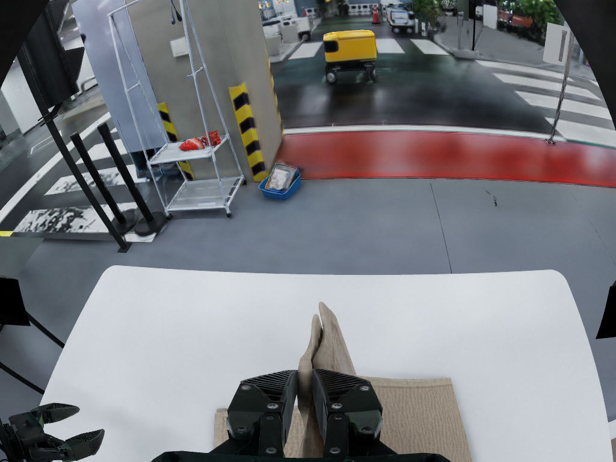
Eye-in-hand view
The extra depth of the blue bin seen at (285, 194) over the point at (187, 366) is 1.60 m.
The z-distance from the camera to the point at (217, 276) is 0.68 m.
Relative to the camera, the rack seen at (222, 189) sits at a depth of 1.98 m.
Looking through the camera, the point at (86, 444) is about 0.29 m away.
